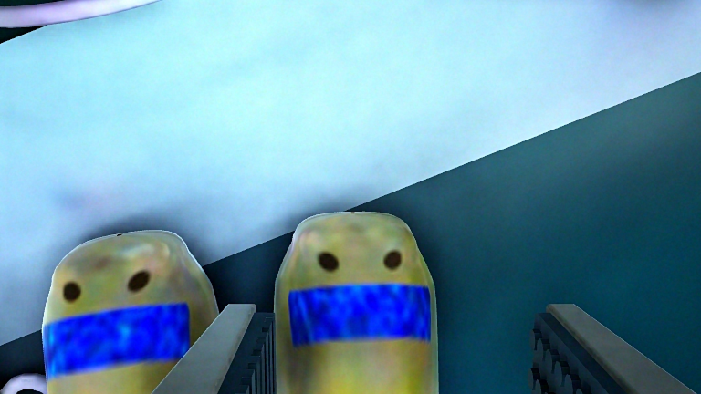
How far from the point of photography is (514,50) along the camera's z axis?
120 millimetres

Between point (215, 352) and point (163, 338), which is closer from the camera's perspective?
point (215, 352)

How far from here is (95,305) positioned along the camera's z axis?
0.335ft

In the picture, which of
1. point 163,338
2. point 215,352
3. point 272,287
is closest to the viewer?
point 215,352

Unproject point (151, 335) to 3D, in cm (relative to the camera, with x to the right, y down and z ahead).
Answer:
(-3.0, 2.1, 10.1)

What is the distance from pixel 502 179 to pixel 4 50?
0.09m

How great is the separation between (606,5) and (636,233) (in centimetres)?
4.4

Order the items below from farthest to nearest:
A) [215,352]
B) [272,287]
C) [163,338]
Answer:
1. [272,287]
2. [163,338]
3. [215,352]

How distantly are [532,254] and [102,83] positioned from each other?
85mm

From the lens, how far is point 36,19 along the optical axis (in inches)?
3.51

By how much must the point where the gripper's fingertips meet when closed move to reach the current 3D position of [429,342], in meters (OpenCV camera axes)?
(0.005, -0.003, 0.008)

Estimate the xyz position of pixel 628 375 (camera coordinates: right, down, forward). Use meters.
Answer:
(0.031, 0.020, 0.073)

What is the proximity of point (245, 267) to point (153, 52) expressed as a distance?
0.138 feet

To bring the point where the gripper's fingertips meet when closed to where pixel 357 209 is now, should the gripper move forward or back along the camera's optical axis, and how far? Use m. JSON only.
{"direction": "forward", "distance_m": 0.024}

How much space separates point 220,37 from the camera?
0.380 feet

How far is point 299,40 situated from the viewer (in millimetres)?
117

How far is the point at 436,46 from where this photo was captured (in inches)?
4.68

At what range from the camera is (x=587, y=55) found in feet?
0.40

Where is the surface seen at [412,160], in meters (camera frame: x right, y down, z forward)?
(0.011, -0.007, 0.122)

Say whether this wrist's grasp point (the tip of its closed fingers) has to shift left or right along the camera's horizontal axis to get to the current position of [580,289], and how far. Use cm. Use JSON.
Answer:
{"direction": "right", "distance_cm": 3.7}

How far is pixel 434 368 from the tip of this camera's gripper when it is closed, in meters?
0.01

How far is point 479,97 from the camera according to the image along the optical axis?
0.12 meters

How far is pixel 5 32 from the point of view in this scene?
0.12 meters

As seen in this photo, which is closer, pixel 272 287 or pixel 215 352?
pixel 215 352

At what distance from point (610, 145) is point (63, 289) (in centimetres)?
10.0
